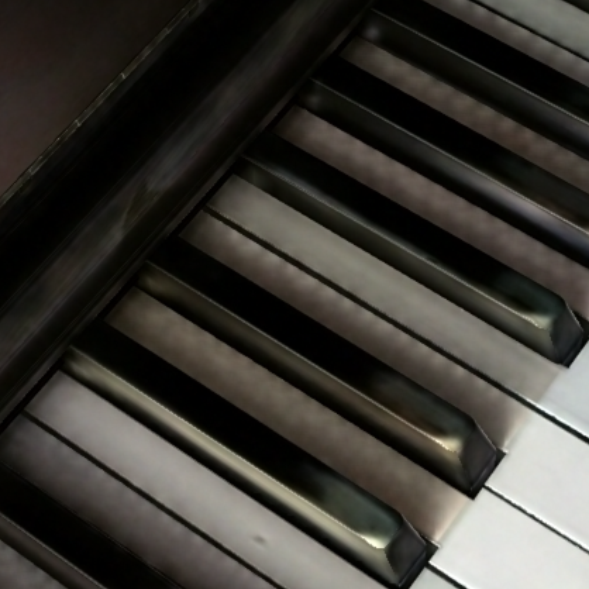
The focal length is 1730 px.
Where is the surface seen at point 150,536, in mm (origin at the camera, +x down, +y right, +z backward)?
(55, -33, -395)

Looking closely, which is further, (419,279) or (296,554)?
(419,279)

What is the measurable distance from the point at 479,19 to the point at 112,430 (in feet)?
0.501

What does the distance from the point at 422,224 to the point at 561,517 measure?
79 millimetres

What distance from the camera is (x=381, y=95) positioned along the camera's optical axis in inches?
17.41

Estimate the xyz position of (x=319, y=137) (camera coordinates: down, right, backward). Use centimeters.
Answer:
(-4.1, 0.6, -45.0)

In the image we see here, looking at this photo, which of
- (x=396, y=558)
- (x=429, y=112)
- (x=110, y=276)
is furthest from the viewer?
(x=429, y=112)

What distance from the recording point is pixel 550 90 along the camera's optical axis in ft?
1.439

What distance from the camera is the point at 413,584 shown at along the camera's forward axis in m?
0.386

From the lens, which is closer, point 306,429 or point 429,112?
point 306,429

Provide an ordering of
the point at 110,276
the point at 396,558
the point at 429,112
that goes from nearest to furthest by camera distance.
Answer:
the point at 396,558 < the point at 110,276 < the point at 429,112

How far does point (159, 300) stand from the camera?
433mm

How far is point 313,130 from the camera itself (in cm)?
45.1

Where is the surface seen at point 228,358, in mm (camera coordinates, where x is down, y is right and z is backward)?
(15, -16, -418)

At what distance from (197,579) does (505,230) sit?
0.385 ft

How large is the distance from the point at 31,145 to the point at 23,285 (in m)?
0.042

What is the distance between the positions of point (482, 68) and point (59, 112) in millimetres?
129

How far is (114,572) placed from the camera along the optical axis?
378 mm

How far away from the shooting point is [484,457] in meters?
0.397

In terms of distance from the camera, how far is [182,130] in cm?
41.3

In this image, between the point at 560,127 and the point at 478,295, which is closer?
the point at 478,295

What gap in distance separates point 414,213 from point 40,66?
0.356 feet

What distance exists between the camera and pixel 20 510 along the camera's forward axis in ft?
1.268
